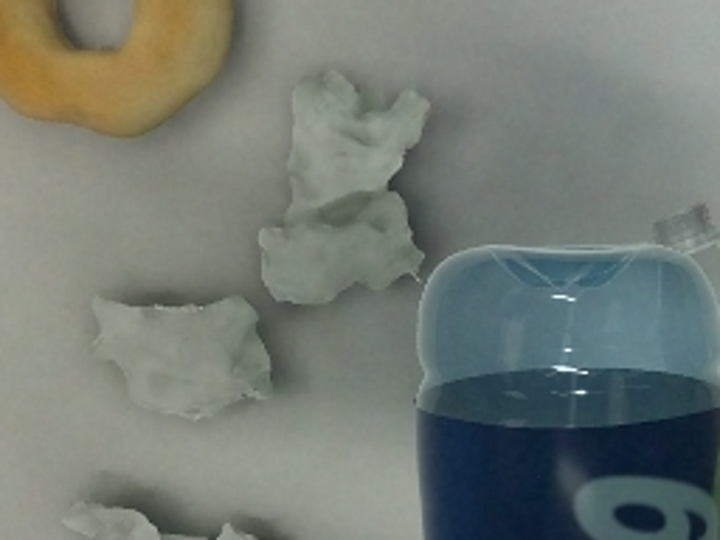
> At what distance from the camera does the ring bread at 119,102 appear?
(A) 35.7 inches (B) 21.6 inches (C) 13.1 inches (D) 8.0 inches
(C) 13.1 inches
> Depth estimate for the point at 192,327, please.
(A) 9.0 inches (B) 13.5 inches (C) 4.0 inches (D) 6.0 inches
(B) 13.5 inches
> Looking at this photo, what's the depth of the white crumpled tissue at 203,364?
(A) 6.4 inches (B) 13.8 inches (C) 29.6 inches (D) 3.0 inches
(B) 13.8 inches
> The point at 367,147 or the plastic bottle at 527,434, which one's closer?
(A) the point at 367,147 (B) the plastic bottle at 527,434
(B) the plastic bottle at 527,434
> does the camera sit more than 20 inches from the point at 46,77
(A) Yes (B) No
(B) No
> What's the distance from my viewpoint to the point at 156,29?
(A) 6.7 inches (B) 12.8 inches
(B) 12.8 inches
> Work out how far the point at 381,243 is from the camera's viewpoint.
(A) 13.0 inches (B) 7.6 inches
(A) 13.0 inches
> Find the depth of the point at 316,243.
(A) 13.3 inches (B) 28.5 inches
(A) 13.3 inches
